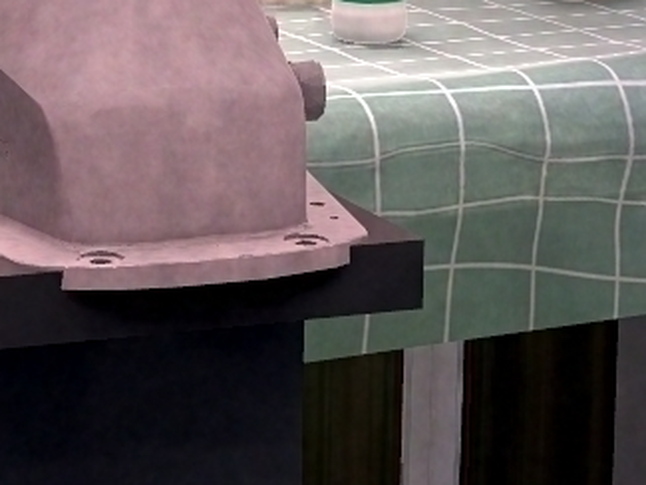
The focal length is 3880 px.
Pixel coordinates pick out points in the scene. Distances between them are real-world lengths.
The straight-line distance between point (422, 352) and point (358, 185) is 3 feet.
Point (358, 185) lies at roughly 6 feet from the camera.
The photo places point (422, 352) at a depth of 9 feet.
Seen from the camera, point (412, 46) lies at a depth of 6 feet.
Point (478, 287) has a depth from the camera of 6 feet.
Between point (505, 213) and point (291, 179), the lens is nearest to point (291, 179).
The depth of point (424, 311) is 6 feet.
